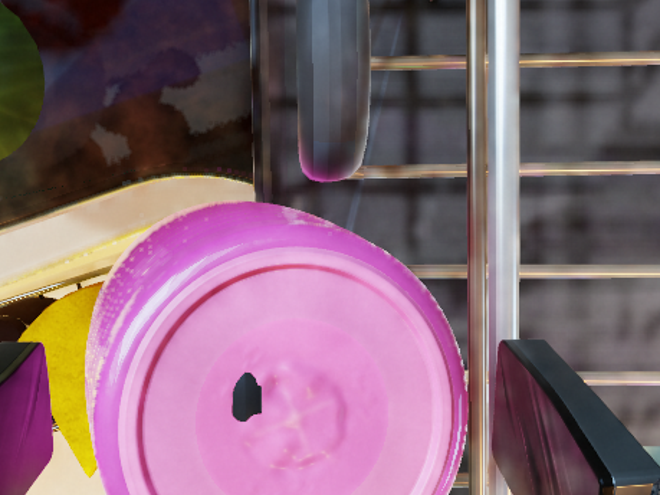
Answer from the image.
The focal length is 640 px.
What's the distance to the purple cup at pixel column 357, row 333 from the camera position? About 98mm
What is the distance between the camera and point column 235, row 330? About 93mm
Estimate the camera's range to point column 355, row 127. About 94mm
